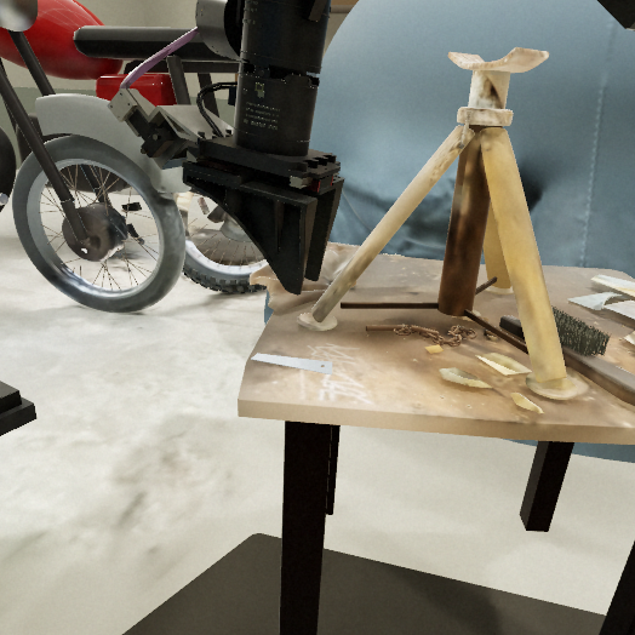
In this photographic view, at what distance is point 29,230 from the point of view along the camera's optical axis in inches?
61.14

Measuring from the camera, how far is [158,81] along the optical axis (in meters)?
1.701

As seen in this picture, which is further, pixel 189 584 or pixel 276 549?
pixel 276 549

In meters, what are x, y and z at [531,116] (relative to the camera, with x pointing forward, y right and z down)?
(0.847, 0.351, -0.329)

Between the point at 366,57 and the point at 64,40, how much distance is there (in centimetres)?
117.6

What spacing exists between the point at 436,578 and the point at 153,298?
111.2cm

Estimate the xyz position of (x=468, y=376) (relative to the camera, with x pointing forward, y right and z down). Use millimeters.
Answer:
(443, 129, 50)

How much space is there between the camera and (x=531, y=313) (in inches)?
17.08

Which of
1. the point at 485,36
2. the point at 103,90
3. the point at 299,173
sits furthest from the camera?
the point at 103,90

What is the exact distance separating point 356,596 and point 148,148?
0.665 m

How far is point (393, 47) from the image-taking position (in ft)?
3.310

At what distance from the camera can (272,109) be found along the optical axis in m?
0.360

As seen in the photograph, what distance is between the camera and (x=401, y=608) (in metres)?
0.743

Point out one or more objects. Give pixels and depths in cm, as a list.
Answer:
- flat white strip (282, 360): 45.8 cm
- wire brush (582, 356): 46.5 cm
- large grey rectangular sheet (634, 312): 58.7 cm
- metal jack stand (475, 196): 48.6 cm

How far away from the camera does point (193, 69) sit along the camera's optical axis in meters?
1.736

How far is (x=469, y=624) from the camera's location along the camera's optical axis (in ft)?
2.375

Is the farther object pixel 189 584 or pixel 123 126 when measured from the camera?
pixel 123 126

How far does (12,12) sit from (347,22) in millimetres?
829
